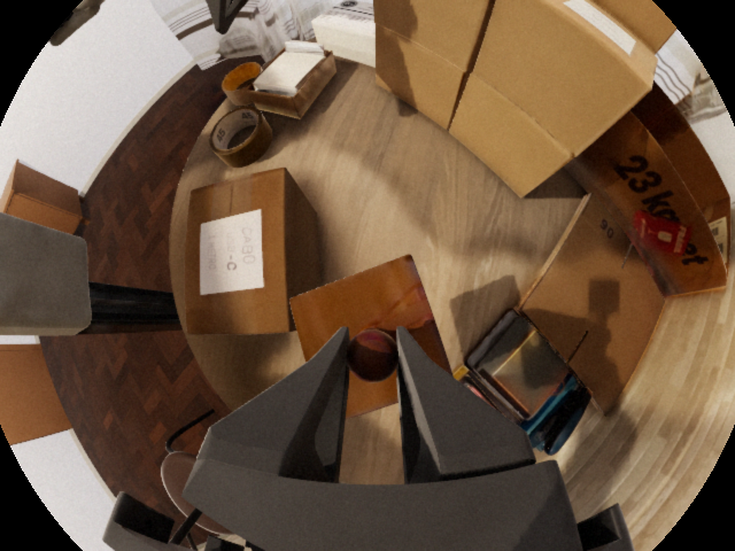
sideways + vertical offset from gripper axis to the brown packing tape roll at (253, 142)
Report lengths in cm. Left by 17.5 cm and up by 8.2 cm.
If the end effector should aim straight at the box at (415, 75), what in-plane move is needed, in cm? Right by 5.3 cm and up by 17.3 cm.
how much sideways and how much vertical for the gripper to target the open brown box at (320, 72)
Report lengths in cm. Left by 8.9 cm and up by 19.3 cm.
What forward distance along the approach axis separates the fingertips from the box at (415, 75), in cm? Roughly 30.8 cm.
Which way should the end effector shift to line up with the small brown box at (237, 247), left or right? Left.
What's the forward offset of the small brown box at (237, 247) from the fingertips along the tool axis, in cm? Roughly 11.2 cm.
